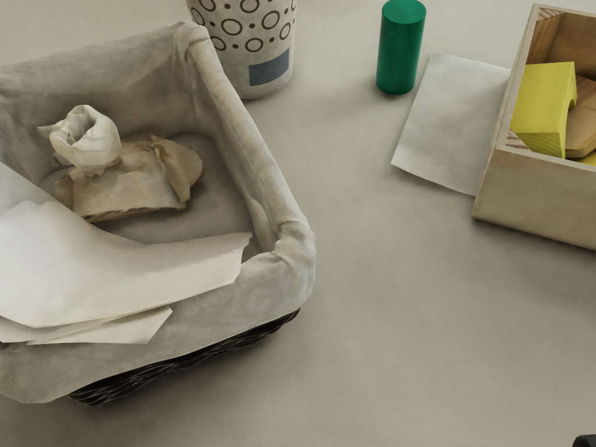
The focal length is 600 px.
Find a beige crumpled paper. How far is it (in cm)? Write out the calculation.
Pixel: (182, 176)
Edges: (163, 170), (194, 151)
Size in pixels = √((194 − 163)² + (170 − 151)²) = 36 px
Physical size ≈ 2.1 cm
Depth = focal length × physical size ÷ size in pixels = 600 × 2.1 ÷ 36 = 35.0 cm
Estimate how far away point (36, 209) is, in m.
0.296
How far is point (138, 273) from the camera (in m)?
0.284
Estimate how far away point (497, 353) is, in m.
0.315
